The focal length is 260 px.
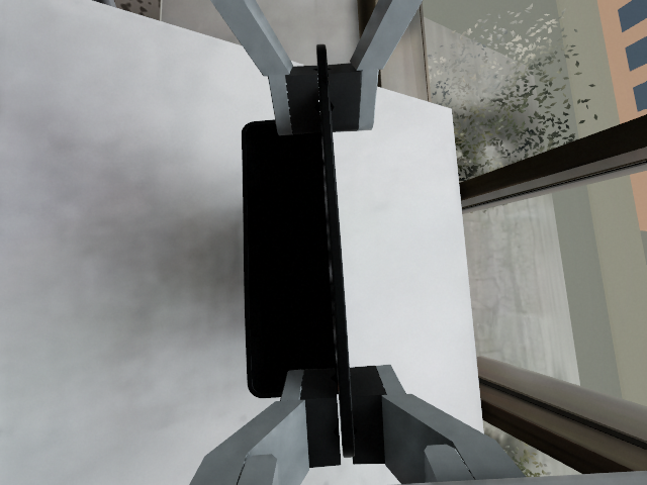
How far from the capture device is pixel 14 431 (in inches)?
5.50

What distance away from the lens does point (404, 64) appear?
1.275 metres

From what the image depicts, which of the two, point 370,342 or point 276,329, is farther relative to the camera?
point 370,342

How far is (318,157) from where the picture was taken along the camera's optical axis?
0.155 m

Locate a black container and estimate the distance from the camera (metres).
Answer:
[288, 306], 0.178 metres

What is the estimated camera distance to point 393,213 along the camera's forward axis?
264 millimetres

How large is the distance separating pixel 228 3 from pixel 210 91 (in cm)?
16.9

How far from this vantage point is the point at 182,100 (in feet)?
0.639

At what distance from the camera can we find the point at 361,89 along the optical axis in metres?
0.076

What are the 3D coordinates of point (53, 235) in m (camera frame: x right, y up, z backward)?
(-0.165, 0.004, -0.156)

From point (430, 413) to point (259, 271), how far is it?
94 mm

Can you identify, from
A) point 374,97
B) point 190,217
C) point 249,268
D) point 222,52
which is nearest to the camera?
point 374,97

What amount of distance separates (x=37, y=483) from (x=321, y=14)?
161.3 cm

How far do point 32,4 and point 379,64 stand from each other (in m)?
0.247

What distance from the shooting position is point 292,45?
1118 mm

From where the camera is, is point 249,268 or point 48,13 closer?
point 249,268

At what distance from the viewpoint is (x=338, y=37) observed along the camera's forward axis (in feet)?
4.018

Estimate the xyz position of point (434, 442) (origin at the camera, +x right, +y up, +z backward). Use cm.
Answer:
(2.2, -4.0, -5.1)
